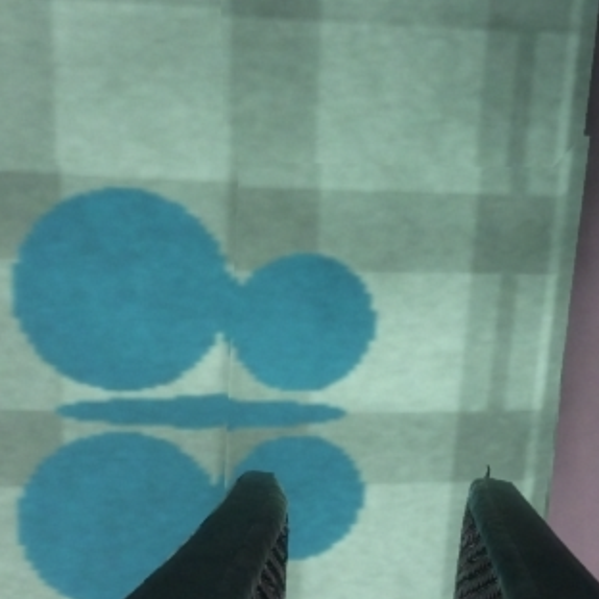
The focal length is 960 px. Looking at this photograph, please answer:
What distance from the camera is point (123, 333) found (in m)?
0.160

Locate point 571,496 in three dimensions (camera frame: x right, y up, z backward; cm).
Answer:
(5.4, -3.9, -18.8)

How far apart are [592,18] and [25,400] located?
11.3 centimetres

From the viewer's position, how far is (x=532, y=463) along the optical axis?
6.98 inches

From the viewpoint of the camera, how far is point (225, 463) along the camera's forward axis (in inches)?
6.68

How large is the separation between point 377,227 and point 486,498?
6.4 centimetres

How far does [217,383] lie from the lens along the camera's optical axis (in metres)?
0.164

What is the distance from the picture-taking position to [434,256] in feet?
0.533

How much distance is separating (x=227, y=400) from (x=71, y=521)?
3.4 cm

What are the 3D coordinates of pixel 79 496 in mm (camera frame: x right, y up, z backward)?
(-37, -34, -168)

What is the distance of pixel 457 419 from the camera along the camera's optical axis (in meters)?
0.172

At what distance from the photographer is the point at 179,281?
0.517 feet

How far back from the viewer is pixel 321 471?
0.565 feet

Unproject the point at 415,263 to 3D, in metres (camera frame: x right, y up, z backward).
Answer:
(0.020, 0.006, -0.163)

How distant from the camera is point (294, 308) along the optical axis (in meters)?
0.162
